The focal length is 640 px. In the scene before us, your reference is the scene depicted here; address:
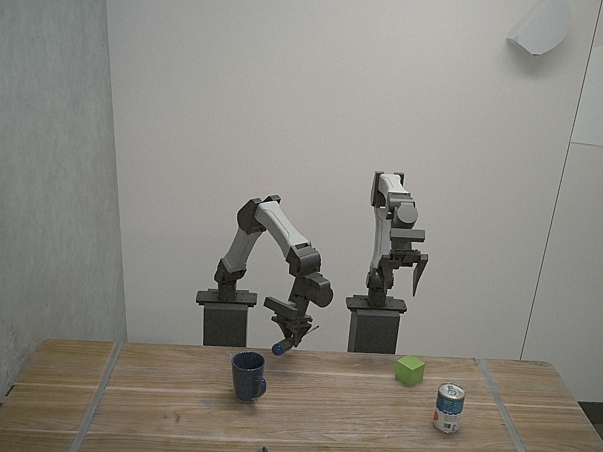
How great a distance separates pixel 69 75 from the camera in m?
1.966

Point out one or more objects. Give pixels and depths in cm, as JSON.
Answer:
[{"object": "green block", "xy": [410, 372], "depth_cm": 172.3}, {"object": "can", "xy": [448, 416], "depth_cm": 155.1}, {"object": "dark blue cup", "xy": [246, 386], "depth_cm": 160.1}]

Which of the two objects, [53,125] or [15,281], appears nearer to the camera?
[15,281]

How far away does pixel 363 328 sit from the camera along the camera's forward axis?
2.113 m

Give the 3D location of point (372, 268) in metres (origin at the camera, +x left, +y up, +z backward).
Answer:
(-0.228, -0.137, -2.068)

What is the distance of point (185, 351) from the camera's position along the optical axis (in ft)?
5.992

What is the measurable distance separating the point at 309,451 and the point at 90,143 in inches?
51.43

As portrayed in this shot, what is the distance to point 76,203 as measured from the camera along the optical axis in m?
2.080

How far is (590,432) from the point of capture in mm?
1609

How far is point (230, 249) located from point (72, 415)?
2.252 feet

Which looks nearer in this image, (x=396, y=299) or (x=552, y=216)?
(x=396, y=299)

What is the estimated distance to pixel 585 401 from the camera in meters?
3.026

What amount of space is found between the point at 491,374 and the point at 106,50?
171.4 centimetres

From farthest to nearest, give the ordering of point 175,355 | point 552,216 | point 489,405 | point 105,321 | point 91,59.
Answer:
1. point 552,216
2. point 105,321
3. point 91,59
4. point 175,355
5. point 489,405

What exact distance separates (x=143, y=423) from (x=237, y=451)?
0.797 ft

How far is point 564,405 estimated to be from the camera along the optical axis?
1.707m

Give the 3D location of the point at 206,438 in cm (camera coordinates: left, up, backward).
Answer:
(22.0, -49.6, -149.6)

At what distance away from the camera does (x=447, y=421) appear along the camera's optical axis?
5.108ft
